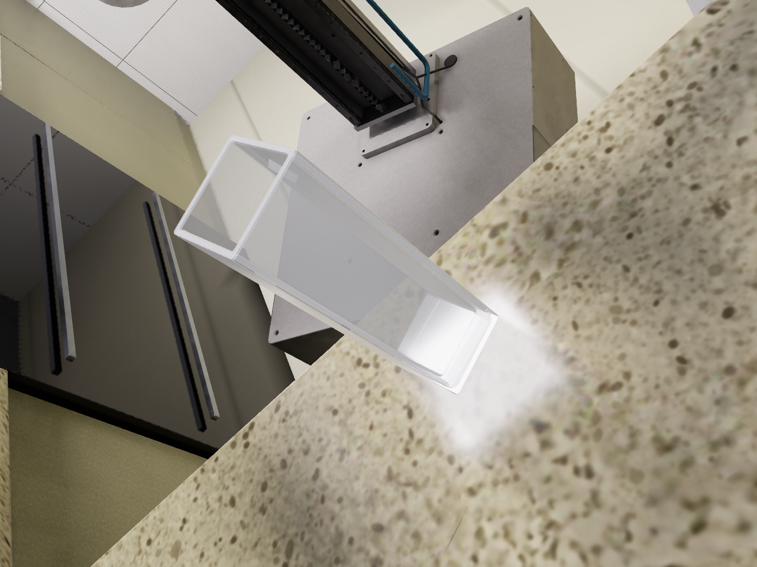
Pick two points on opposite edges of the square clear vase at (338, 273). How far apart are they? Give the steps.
Physical size ≈ 8.0 cm
Opposite edges: (313, 316), (374, 213)
Apparent size = √((374 - 313)² + (316 - 213)²) = 120 px
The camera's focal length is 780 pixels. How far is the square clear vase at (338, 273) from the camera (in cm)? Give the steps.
Distance = focal length × physical size / apparent size = 780 × 8.0 / 120 = 52.0 cm
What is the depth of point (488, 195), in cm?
128.4
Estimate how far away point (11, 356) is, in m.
1.200
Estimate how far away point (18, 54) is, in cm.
209.3
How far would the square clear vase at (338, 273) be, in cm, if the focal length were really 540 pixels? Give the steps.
Distance = focal length × physical size / apparent size = 540 × 8.0 / 120 = 36.0 cm
